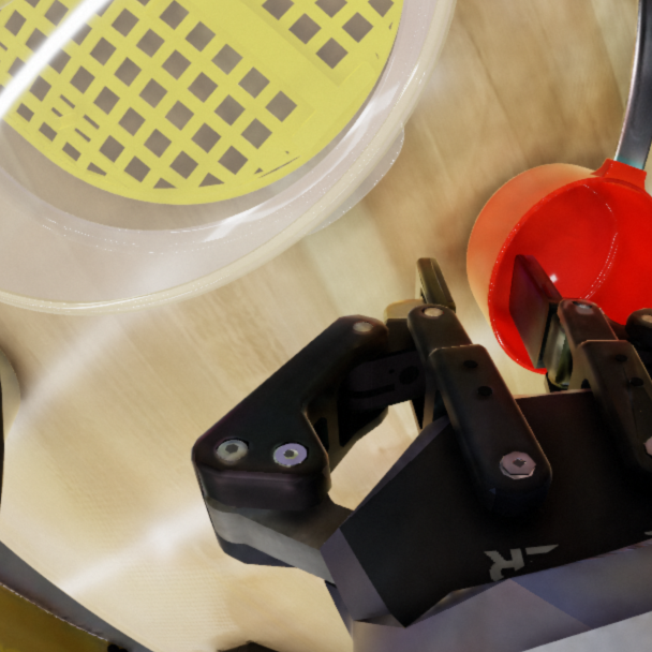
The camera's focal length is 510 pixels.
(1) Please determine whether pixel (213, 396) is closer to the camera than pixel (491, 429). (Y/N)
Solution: N
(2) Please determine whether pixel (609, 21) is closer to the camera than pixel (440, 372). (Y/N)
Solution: N
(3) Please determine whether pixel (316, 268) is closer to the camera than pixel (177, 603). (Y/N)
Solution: Y
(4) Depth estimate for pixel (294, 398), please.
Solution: 9.5 cm
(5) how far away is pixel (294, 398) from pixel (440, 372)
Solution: 2.8 cm
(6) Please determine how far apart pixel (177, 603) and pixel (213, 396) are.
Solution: 17.6 cm
